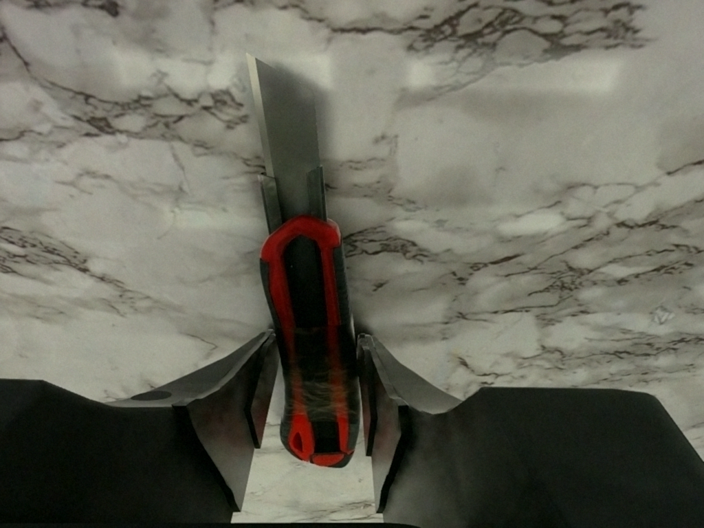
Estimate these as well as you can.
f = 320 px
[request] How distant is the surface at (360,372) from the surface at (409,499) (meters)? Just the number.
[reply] 0.063
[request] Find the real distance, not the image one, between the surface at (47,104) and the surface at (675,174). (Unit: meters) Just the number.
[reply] 0.214
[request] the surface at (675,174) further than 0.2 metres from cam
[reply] no
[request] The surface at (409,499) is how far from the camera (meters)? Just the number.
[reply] 0.071
